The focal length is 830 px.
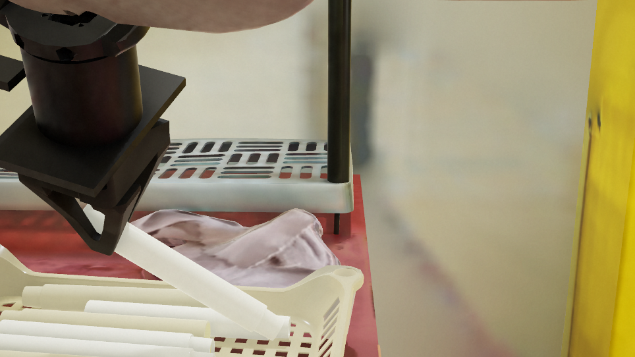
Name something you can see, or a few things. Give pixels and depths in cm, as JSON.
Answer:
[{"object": "grey shoe rack", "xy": [342, 197], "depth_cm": 80.9}, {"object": "white rod", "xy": [133, 251], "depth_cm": 51.1}]

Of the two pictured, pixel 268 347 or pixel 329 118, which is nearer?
pixel 268 347

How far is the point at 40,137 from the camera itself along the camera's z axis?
44.0cm

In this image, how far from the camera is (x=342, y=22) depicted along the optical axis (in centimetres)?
76.3

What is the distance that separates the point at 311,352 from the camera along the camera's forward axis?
0.559 m

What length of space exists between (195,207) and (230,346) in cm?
27.5

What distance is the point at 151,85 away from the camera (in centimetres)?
47.8

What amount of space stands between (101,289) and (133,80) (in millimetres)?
225

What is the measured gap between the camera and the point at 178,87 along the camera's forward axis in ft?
1.574

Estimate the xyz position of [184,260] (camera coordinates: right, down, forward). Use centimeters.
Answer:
(-8.3, 5.1, 51.7)

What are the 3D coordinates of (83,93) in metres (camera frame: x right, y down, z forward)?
(-0.116, -0.042, 0.412)

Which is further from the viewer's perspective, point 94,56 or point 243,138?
point 243,138

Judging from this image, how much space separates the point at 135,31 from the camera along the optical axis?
398 mm

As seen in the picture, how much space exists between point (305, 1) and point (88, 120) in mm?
189

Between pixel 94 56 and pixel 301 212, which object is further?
pixel 301 212

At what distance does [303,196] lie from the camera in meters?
0.810

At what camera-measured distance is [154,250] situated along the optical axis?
513 millimetres

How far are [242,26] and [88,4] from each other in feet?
0.251
